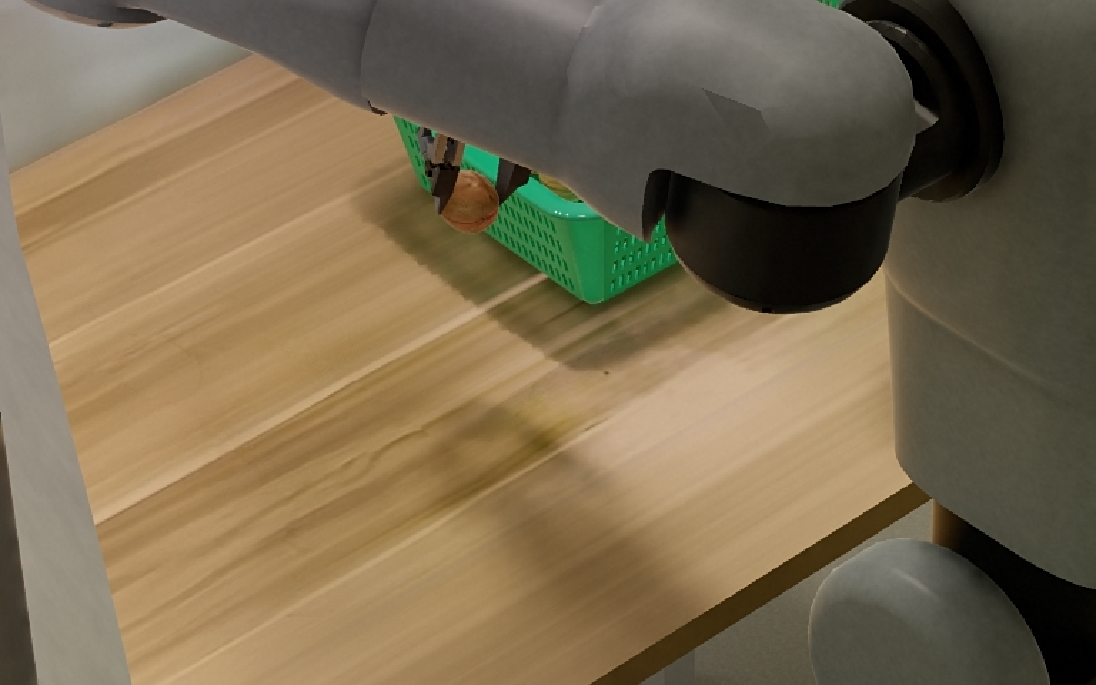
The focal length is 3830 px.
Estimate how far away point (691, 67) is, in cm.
162.8
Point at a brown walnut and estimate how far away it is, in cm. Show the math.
Location: (465, 211)
Opposite edges: (461, 232), (485, 177)
Apparent span = √((485 − 461)² + (232 − 177)²) = 60 px
Actual span ≈ 3.6 cm
Depth = focal length × actual span ÷ apparent span = 3830 × 3.6 ÷ 60 = 229.8 cm
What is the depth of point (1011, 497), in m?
1.882
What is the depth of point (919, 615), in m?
1.911
